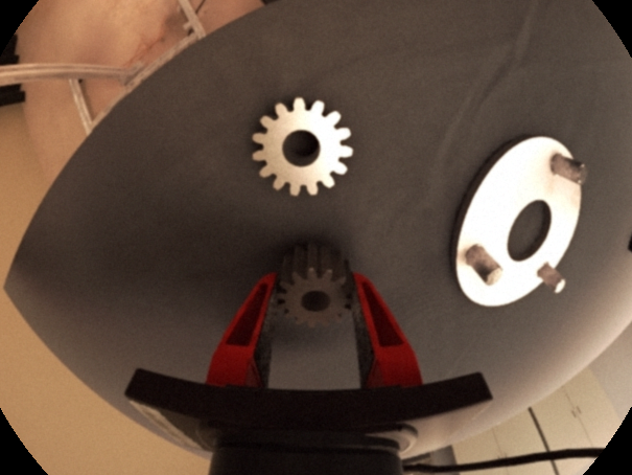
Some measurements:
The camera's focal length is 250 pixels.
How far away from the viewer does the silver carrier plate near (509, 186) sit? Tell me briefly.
Somewhere near 11.9 cm.

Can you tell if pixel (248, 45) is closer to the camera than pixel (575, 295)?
Yep.

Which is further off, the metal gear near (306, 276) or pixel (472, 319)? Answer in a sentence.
Pixel (472, 319) is deeper.

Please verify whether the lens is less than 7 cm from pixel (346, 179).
Nope.

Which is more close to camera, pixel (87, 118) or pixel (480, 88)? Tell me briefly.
Pixel (480, 88), I think.

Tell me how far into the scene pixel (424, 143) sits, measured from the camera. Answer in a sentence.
The depth is 11.8 cm.

